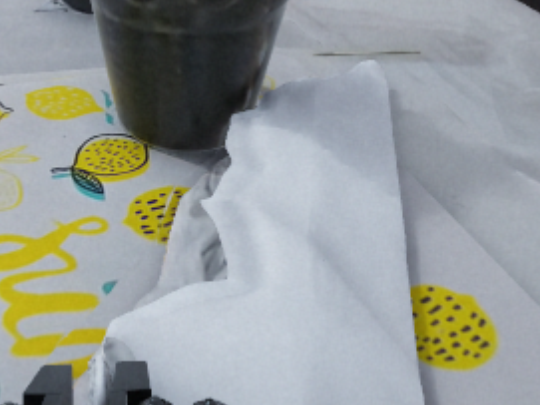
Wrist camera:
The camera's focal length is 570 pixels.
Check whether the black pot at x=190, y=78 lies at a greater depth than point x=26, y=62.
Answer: No.
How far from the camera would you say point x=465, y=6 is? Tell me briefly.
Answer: About 50.2 centimeters from the camera.
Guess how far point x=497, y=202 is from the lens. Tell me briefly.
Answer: I'd say 31.3 centimeters.
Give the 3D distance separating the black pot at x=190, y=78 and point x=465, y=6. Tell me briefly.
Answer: 33.0 centimeters
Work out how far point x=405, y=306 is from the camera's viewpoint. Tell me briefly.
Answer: It's about 23.4 centimeters away.
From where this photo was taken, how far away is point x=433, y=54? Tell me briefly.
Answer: Roughly 42.8 centimeters from the viewpoint.
